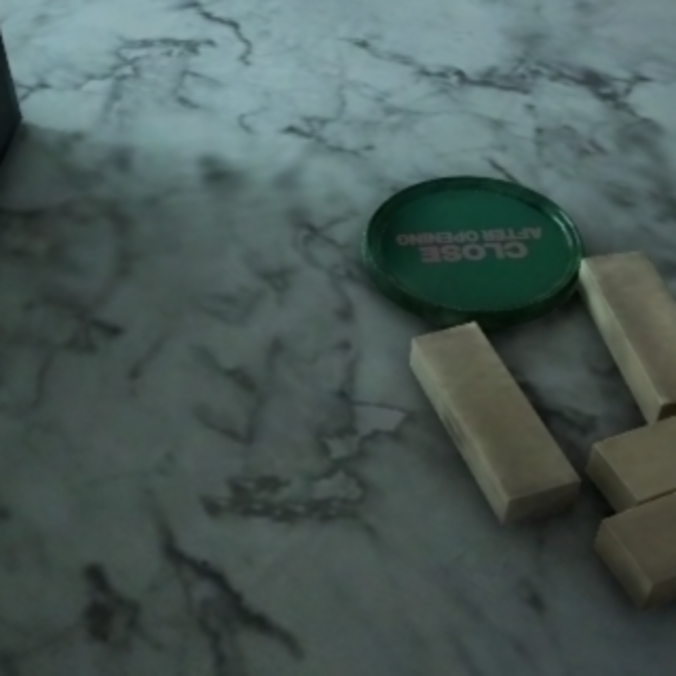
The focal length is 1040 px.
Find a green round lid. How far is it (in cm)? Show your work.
Position in the image: (423, 246)
Edges: (363, 252), (584, 252)
Size in the image = 584 − 363 = 221 px
Actual size ≈ 8.6 cm
Depth = focal length × actual size ÷ size in the image = 1040 × 8.6 ÷ 221 = 40.5 cm
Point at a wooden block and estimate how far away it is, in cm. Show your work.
Position in the image: (512, 425)
Edges: (456, 443), (529, 401)
Size in the image = √((529 − 456)² + (443 − 401)²) = 84 px
Actual size ≈ 2.8 cm
Depth = focal length × actual size ÷ size in the image = 1040 × 2.8 ÷ 84 = 34.7 cm
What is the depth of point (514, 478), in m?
0.325
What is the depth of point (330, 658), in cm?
30.2
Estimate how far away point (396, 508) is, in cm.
33.8
